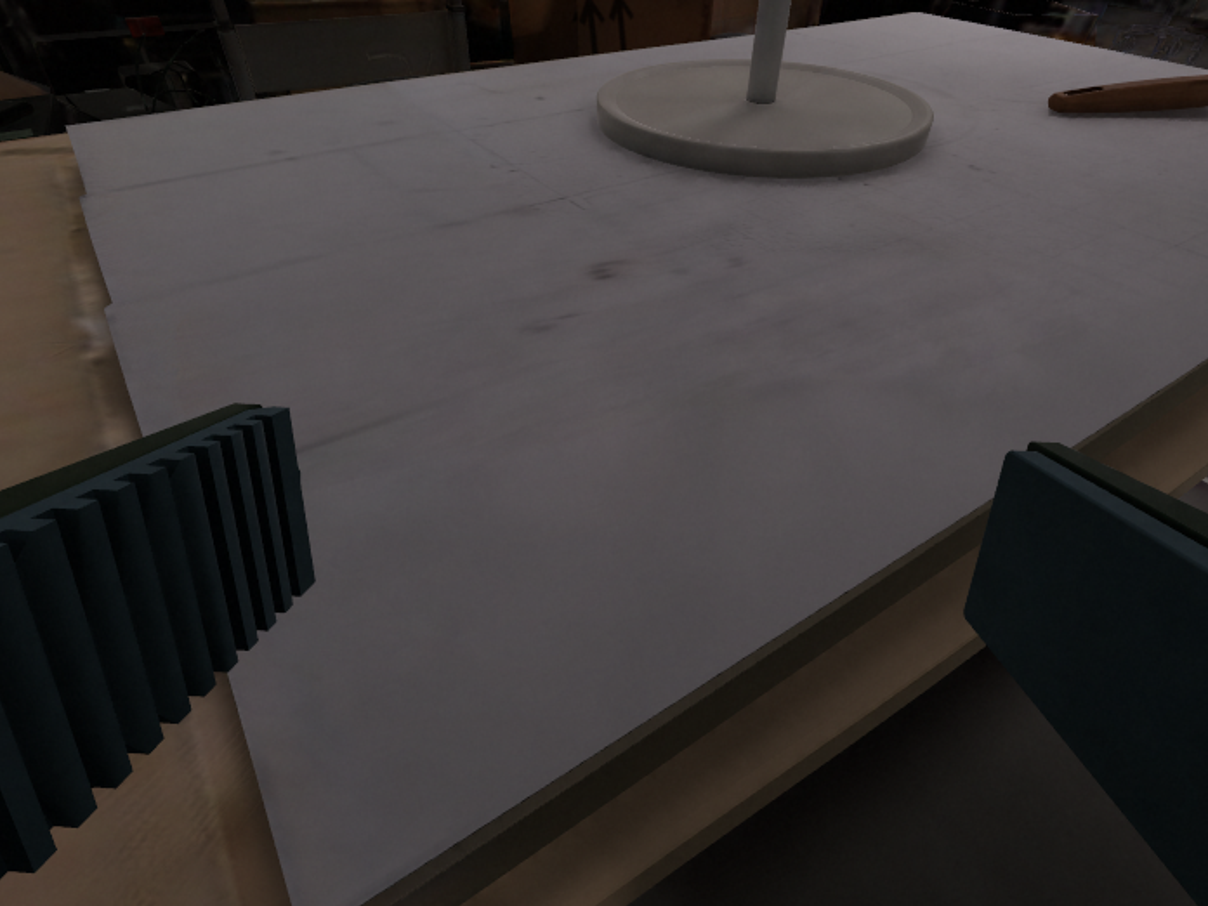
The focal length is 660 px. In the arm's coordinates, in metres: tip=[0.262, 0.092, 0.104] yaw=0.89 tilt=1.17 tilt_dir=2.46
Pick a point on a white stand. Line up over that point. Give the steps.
White stand: pixel (665, 117)
Where the gripper would land: (619, 796)
Gap right in the image ≈ 0.004 m
Gap up in the image ≈ 0.384 m
Image right, in the arm's axes = (cos(yaw), sin(yaw)) = (cos(0.89), sin(0.89)) = (0.629, 0.777)
Image up, in the arm's axes = (-sin(yaw), cos(yaw)) = (-0.777, 0.629)
Move = gap right * image right + gap up * image up = 0.004 * (0.629, 0.777) + 0.384 * (-0.777, 0.629) = (-0.296, 0.245) m
Goal = tip + move = (0.262, 0.092) + (-0.296, 0.245) = (-0.034, 0.337) m
Distance to move = sqrt((-0.296)^2 + 0.245^2) = 0.384 m
Lined up already (within 0.02 m)? 0.384 >= 0.02, so no
